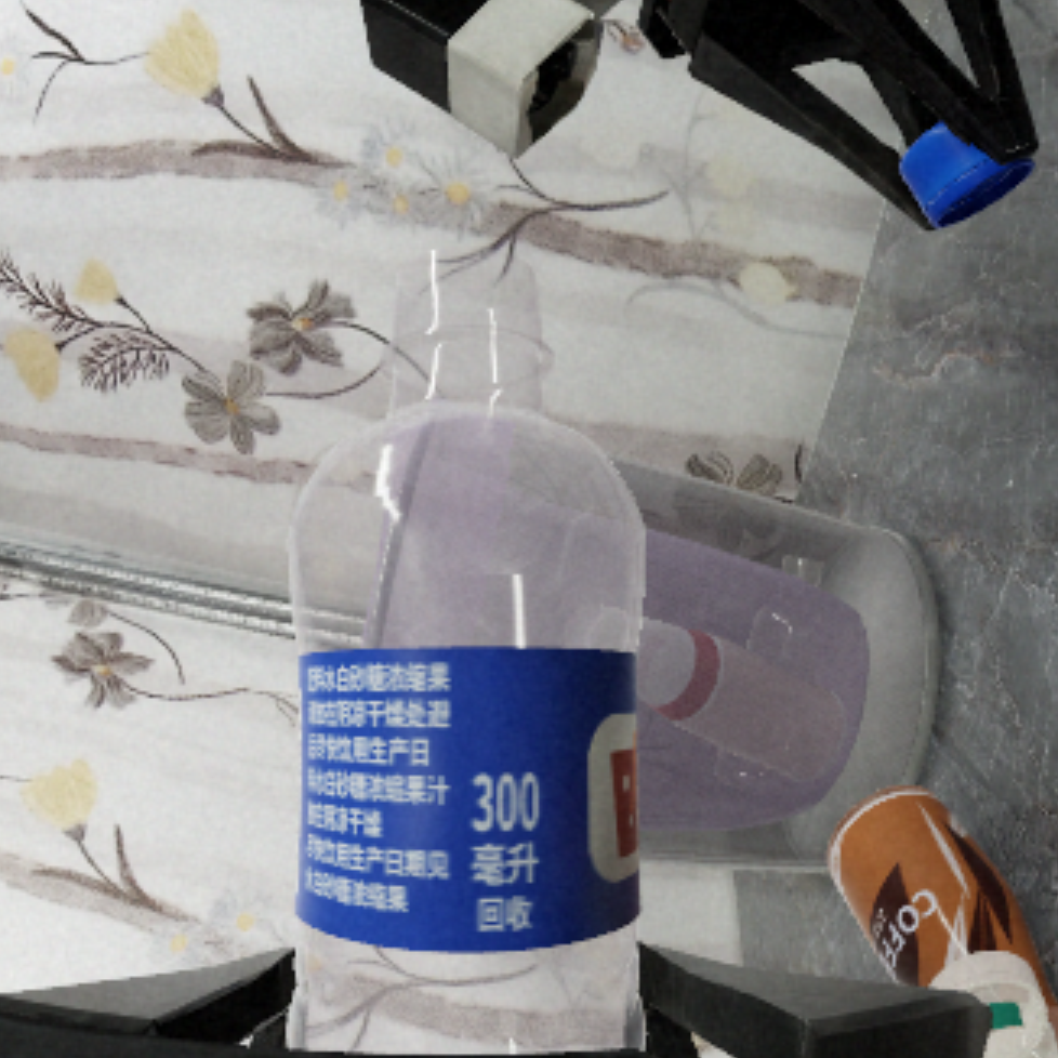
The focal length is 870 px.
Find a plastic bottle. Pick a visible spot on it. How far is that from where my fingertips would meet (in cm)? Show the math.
Where the fingertips would meet: at (467, 987), depth ≈ 14.2 cm
Plastic bottle: at (501, 761), depth ≈ 11.4 cm
Forward = object depth - fingertip depth = 11.4 - 14.2 = -2.8 cm
Right of the fingertips ≈ 0.4 cm
Down from the fingertips ≈ -5.0 cm
Total distance = sqrt(forward^2 + right^2 + down^2) = sqrt((-2.8)^2 + 0.4^2 + (-5.0)^2) = 5.7 cm
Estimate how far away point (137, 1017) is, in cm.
7.3
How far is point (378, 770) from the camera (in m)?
0.116
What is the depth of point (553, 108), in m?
0.190
